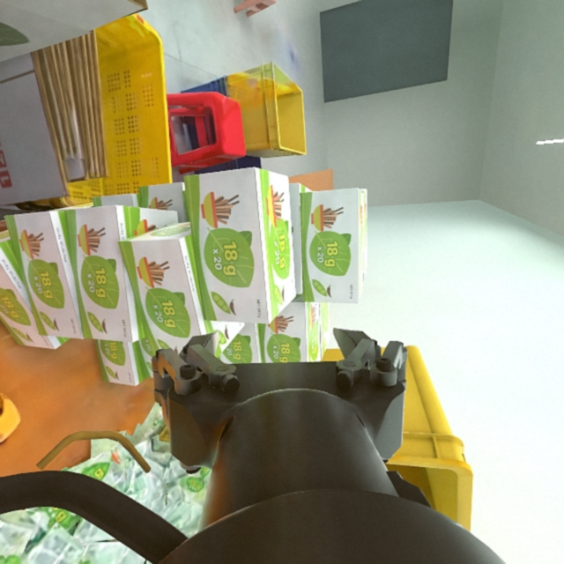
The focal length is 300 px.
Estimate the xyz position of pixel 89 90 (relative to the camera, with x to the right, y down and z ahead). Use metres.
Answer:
(-0.388, -0.386, 0.595)

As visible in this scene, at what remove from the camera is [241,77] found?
4.887 feet

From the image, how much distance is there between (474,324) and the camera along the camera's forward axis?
163.6 centimetres

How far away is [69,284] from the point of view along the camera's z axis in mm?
315

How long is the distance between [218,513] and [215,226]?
23.8 centimetres

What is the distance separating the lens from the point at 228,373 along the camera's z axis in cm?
11.5

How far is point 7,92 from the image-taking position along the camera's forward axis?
537mm

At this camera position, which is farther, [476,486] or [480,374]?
[480,374]

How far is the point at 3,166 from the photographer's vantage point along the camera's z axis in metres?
0.588

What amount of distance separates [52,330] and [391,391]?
0.384 meters

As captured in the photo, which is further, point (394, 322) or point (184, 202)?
point (394, 322)

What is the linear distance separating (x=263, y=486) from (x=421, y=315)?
6.346 feet

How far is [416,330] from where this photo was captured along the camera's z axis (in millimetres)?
1640

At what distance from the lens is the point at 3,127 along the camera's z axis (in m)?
0.561

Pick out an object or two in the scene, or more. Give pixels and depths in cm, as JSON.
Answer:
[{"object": "white green product box", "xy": [226, 244], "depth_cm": 27.0}, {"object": "red stool", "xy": [225, 140], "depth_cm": 133.3}]

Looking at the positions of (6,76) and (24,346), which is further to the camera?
(6,76)

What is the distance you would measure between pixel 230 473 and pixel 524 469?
1.218m

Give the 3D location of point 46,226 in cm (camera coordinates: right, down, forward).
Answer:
(-24.1, -5.6, 30.2)
